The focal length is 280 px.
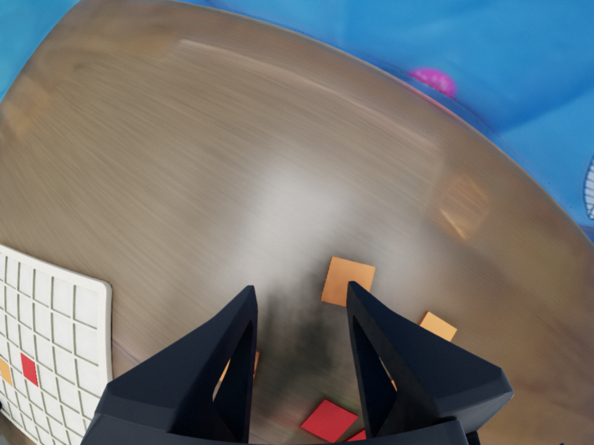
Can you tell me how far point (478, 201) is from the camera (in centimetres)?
15.6

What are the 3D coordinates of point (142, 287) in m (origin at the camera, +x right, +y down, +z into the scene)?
(-0.099, 0.042, 0.155)

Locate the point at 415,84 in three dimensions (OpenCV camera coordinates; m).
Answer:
(0.128, -0.150, 0.255)

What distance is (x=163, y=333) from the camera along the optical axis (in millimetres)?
151

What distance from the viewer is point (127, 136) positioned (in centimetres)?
17.1

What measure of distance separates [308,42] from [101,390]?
300 millimetres

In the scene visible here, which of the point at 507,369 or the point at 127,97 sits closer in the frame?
the point at 507,369

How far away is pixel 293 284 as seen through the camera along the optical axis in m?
0.153

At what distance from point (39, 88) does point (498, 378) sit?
412 mm

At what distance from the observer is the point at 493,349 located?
5.57 inches

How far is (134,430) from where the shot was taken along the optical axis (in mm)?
32

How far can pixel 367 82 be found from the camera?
0.557ft

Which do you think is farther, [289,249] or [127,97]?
[127,97]

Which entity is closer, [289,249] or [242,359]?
[242,359]

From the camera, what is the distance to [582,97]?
0.095m

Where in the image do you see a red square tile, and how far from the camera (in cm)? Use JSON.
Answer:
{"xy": [29, 372], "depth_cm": 13.8}

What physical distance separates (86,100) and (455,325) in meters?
0.340

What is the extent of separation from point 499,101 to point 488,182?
0.105 m
